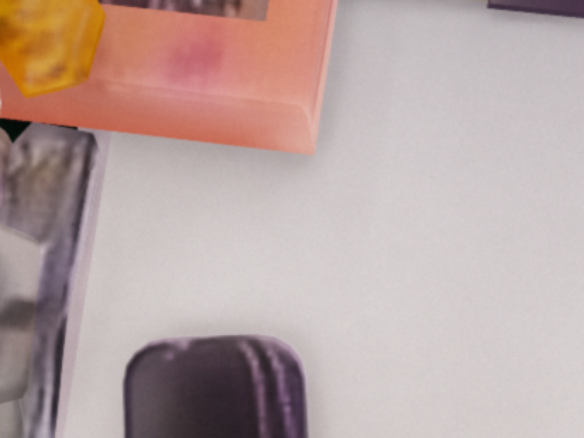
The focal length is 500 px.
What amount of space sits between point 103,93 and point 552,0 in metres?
0.11

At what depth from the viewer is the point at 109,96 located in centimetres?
11.6

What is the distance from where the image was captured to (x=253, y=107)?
11.3 centimetres

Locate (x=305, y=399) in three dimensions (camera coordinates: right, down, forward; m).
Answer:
(0.002, 0.043, 0.113)

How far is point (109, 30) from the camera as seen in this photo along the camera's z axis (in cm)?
11.4

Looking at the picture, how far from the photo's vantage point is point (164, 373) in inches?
4.35

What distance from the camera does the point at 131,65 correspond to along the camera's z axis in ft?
0.37

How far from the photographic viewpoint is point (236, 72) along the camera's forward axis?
11.3cm

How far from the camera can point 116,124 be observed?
0.13 meters

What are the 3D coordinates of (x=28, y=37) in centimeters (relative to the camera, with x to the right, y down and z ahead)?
(-5.7, -3.7, 10.6)

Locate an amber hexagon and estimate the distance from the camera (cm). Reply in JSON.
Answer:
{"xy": [62, 13], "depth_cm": 10.8}

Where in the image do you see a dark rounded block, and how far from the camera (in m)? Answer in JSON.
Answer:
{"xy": [230, 402], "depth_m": 0.110}

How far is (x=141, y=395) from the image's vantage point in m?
0.11
